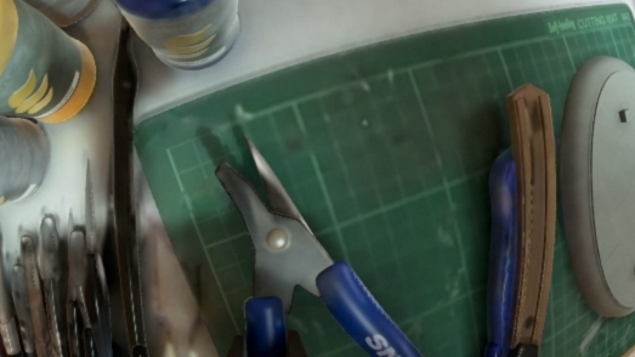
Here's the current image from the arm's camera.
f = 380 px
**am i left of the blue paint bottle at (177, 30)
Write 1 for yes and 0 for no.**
0

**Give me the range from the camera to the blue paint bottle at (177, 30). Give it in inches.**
The distance from the camera to the blue paint bottle at (177, 30) is 3.6 inches.

